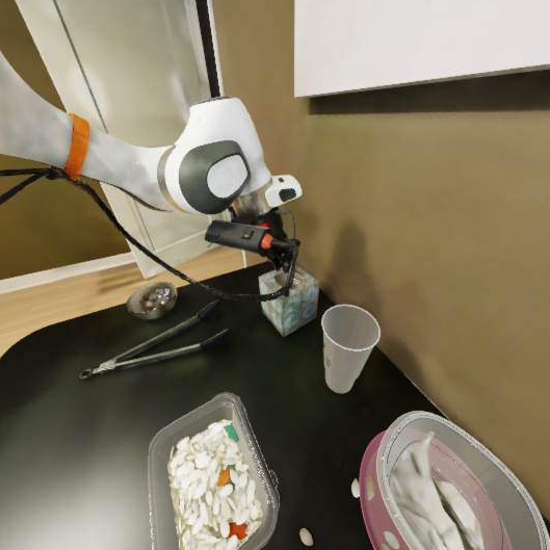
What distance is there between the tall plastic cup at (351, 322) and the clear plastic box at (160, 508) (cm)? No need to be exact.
38 centimetres
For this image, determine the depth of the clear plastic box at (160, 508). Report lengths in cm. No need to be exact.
33 centimetres
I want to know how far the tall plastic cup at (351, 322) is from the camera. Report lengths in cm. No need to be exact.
44 centimetres
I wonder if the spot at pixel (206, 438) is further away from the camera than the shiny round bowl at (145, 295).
Nope
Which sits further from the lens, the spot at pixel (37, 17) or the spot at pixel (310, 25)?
The spot at pixel (37, 17)
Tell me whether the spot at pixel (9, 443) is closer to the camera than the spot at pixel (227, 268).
Yep
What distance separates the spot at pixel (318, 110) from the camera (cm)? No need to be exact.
47 centimetres
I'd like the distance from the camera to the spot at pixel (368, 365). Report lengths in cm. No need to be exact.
51 centimetres
